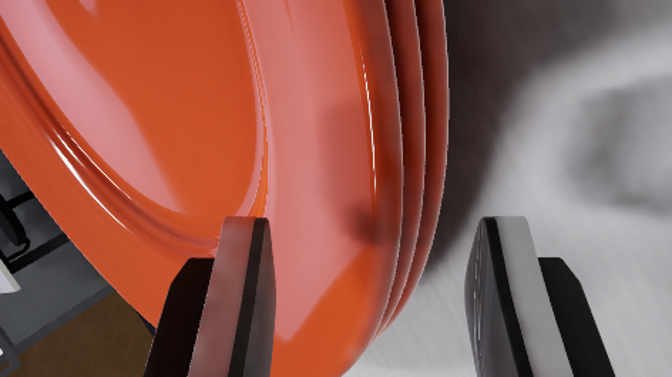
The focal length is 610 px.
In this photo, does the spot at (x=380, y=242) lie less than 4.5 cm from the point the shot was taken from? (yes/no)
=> no
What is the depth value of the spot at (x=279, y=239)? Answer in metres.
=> about 0.138 m
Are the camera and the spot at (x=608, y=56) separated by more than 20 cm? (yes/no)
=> no
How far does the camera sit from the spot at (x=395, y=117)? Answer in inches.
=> about 3.4 in
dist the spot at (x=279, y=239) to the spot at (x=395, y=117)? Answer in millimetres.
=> about 60 mm
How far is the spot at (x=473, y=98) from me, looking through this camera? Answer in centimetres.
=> about 11.5 cm
